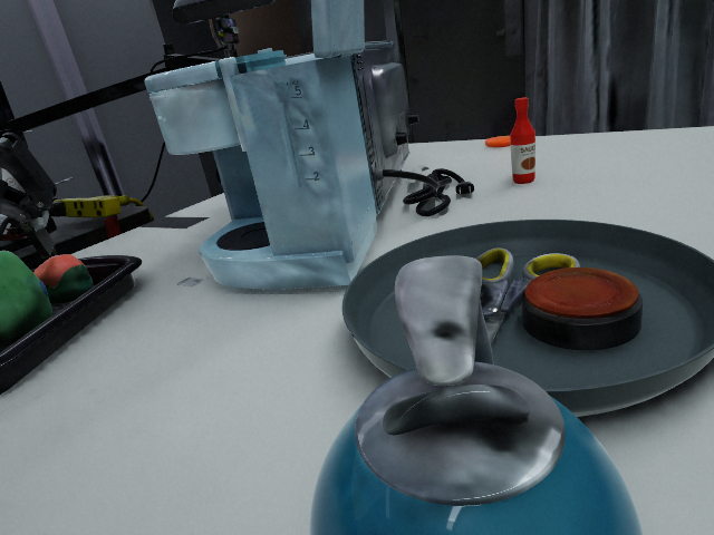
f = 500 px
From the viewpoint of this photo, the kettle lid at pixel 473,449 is 15.5 cm away.
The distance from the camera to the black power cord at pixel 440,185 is 67.7 cm.
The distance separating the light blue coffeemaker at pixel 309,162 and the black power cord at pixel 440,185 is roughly 30.6 cm.
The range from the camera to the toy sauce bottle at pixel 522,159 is 66.1 cm.
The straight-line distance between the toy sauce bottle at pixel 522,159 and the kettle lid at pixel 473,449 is 57.3 cm.
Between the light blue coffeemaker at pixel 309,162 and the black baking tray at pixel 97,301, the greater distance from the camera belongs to the black baking tray.
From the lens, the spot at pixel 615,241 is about 41.1 cm away.
